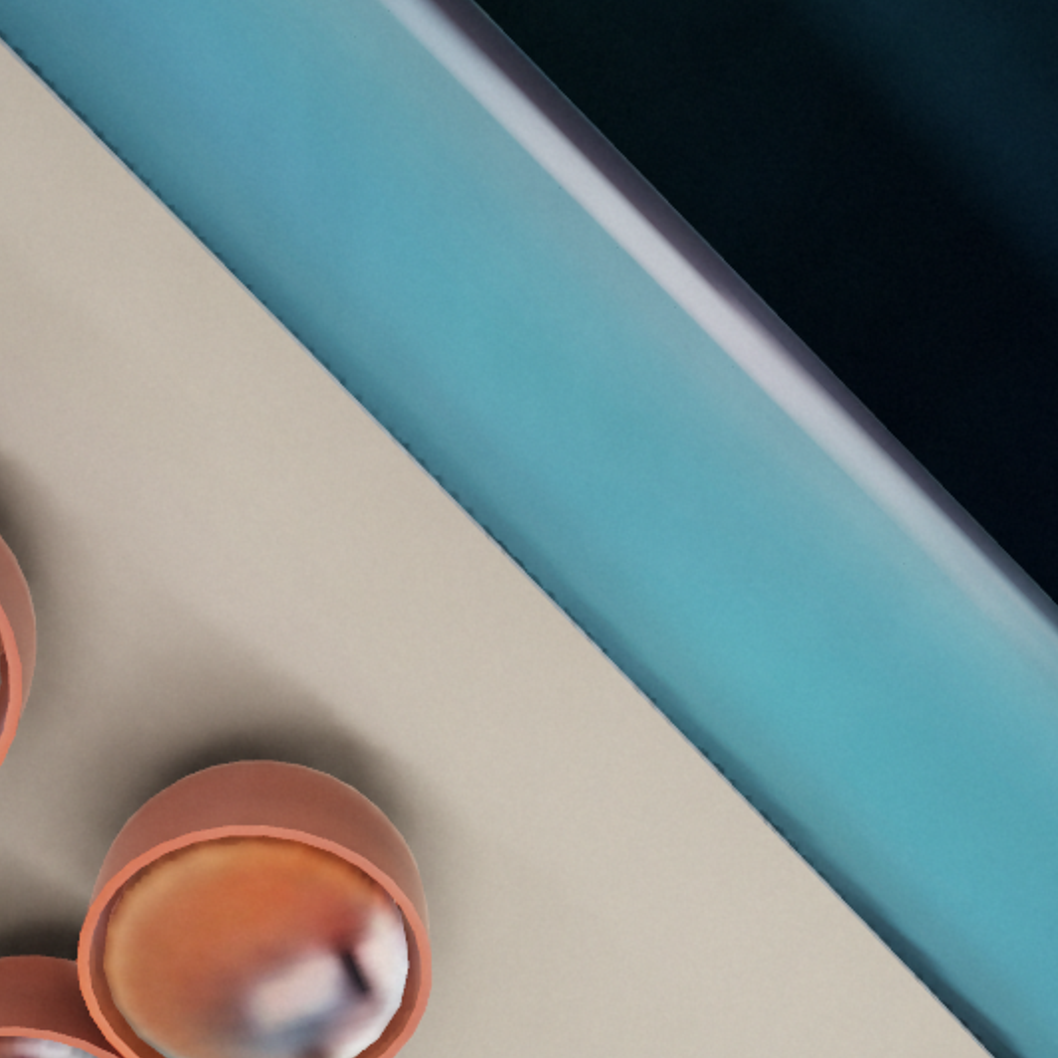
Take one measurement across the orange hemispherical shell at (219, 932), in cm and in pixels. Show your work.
True size ~ 5.4 cm
Edges: (82, 932), (429, 932)
Size in the image = 429 - 82 = 347 px
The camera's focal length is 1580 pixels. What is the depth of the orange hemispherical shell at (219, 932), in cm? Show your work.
Distance = focal length * true size / size in the image = 1580 * 5.4 / 347 = 24.6 cm
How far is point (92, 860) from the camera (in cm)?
28.2
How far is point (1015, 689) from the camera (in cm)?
26.8
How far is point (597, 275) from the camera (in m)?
0.238
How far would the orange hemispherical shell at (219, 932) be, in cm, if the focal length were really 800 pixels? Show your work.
Distance = focal length * true size / size in the image = 800 * 5.4 / 347 = 12.4 cm
